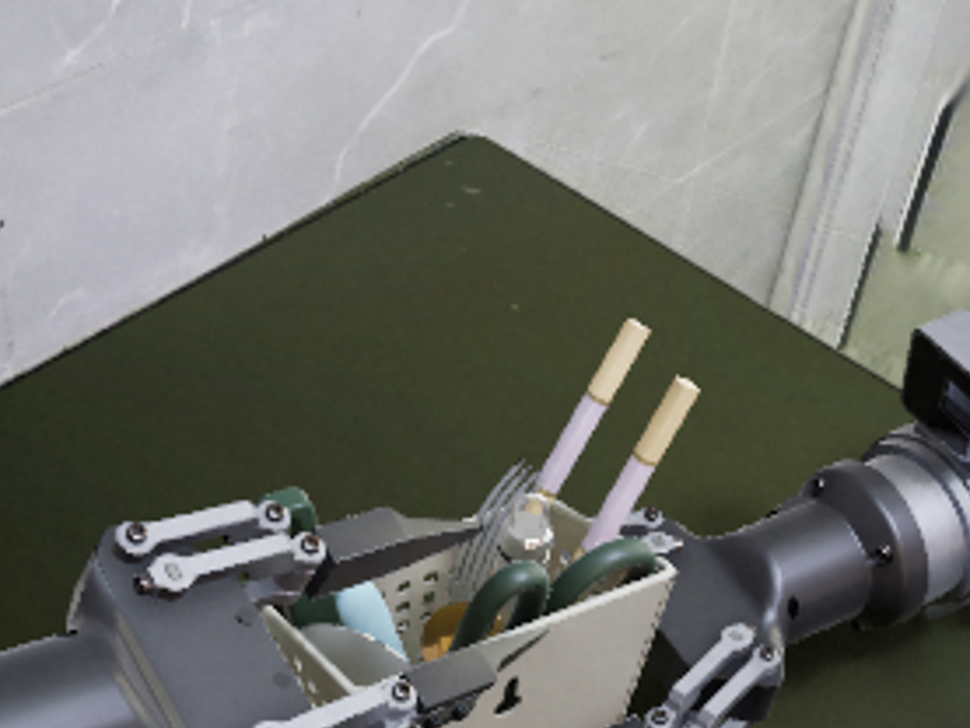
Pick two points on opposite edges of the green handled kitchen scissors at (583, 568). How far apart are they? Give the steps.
Physical size ≈ 6.6 cm
Edges: (462, 614), (650, 543)
Size in pixels = √((650 − 462)² + (614 − 543)²) = 201 px
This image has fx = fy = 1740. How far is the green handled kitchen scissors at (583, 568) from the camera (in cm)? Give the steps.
Depth = focal length × physical size ÷ size in pixels = 1740 × 6.6 ÷ 201 = 57.1 cm
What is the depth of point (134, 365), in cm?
84.3
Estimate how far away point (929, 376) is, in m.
0.66
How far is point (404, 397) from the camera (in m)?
0.85
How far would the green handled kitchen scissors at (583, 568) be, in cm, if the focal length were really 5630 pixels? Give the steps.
Depth = focal length × physical size ÷ size in pixels = 5630 × 6.6 ÷ 201 = 184.9 cm
